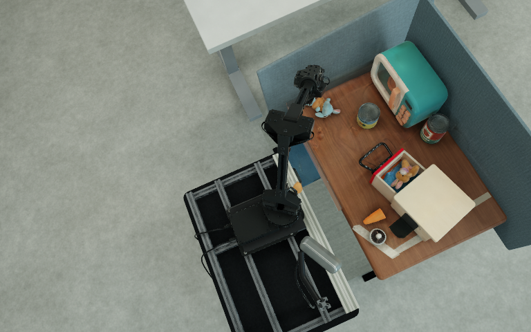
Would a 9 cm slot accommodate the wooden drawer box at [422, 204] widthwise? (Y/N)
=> N.
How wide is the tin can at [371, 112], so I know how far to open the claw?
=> 6.3 cm.
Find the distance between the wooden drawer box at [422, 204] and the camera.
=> 102.2 cm.
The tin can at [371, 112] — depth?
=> 117.6 cm.
